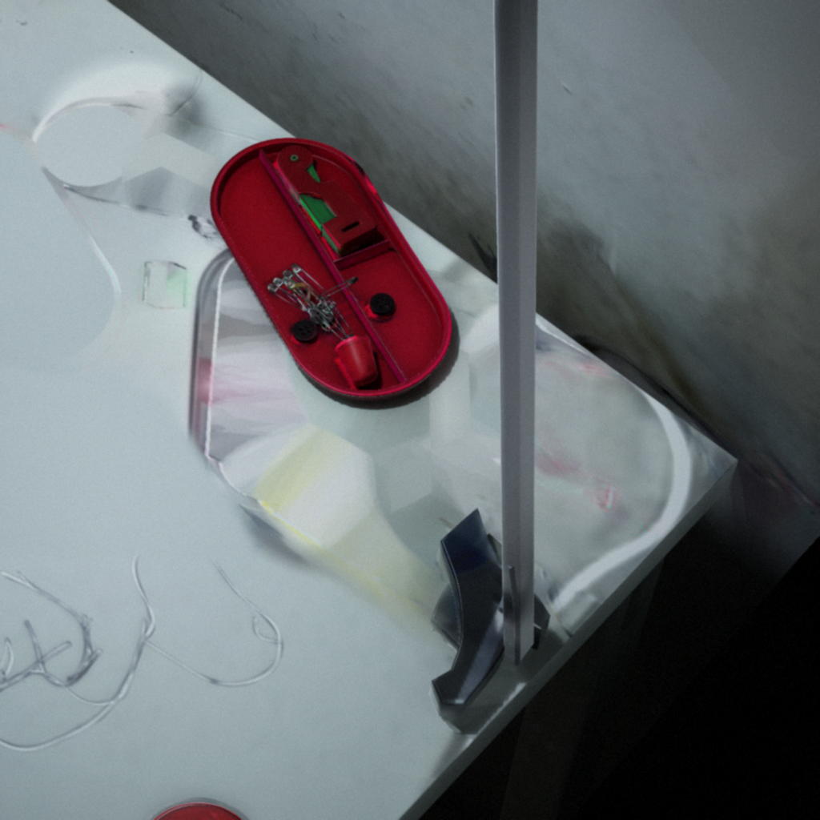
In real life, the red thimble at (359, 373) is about 2.1 cm long.
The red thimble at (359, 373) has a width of 1.4 cm.
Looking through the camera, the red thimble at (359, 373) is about 87.0 cm away.
